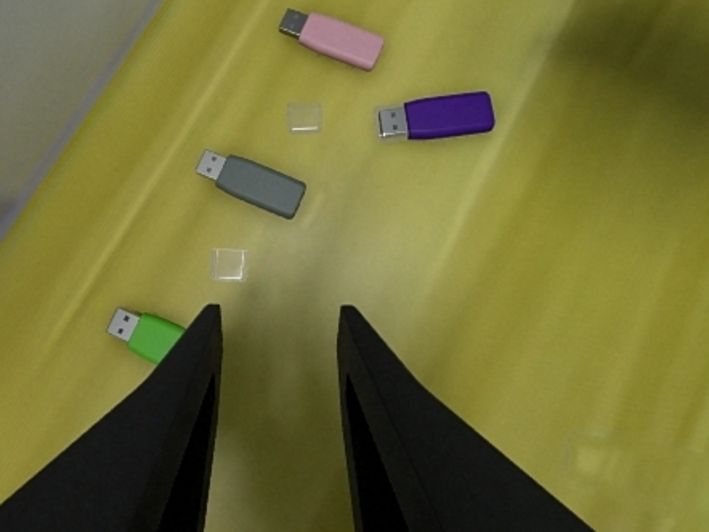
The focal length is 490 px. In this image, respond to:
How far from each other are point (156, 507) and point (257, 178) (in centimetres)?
17.0

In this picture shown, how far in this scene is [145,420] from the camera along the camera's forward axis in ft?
0.21

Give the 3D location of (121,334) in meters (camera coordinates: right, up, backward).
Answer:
(-0.102, -0.029, -0.201)

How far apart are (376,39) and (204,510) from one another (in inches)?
8.19

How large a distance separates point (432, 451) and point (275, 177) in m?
0.17

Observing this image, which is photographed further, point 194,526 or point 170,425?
point 194,526

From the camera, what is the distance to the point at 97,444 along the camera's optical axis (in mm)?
60

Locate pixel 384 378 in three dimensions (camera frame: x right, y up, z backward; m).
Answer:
(0.004, -0.017, -0.082)

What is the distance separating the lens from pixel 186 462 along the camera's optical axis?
9.4 centimetres

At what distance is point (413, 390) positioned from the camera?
0.08m

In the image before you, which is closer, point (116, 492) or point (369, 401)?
point (116, 492)

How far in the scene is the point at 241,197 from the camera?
214 millimetres

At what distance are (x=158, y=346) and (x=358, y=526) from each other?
0.13 m

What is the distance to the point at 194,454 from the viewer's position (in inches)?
3.72

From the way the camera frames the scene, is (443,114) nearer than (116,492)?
No

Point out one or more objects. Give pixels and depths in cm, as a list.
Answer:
- grey usb drive (257,181): 21.4 cm
- purple usb drive (453,109): 23.0 cm

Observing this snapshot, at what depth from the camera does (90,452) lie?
5.8 centimetres

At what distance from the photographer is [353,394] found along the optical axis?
10.5 centimetres
